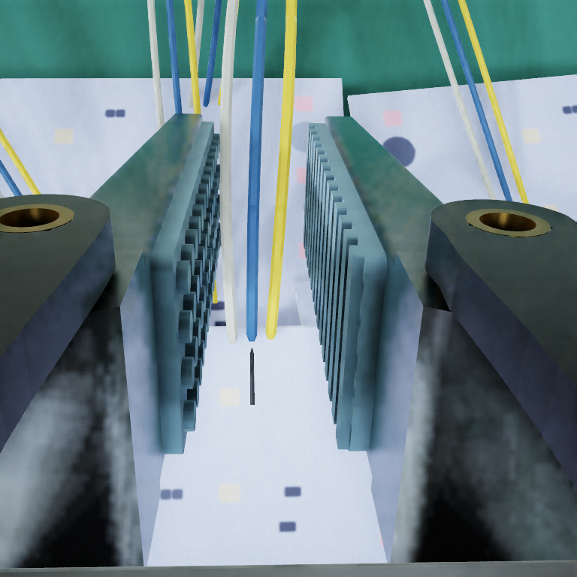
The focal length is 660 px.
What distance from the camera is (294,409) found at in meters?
0.12

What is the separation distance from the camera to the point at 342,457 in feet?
0.39

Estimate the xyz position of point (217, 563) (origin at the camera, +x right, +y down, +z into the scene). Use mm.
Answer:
(-12, 47, 113)

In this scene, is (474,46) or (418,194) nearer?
(418,194)

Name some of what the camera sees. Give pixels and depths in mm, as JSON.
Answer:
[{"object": "cable", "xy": [499, 118], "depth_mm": 130}]

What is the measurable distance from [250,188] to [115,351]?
6.9cm

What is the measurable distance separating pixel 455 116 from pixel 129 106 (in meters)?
0.07

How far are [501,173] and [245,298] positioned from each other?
5.6 cm

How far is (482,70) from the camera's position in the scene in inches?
5.12

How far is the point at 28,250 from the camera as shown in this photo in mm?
41

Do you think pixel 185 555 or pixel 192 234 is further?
pixel 185 555

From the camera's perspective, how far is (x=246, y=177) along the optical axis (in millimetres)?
132

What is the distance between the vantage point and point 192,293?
6.6 centimetres

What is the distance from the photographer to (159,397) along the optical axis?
63mm

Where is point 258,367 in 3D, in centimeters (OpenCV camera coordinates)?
(-0.6, 1.4, 12.0)

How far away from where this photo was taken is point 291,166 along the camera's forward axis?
0.436 feet

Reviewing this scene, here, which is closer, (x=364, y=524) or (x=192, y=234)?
(x=192, y=234)

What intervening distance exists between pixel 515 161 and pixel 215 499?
86 millimetres
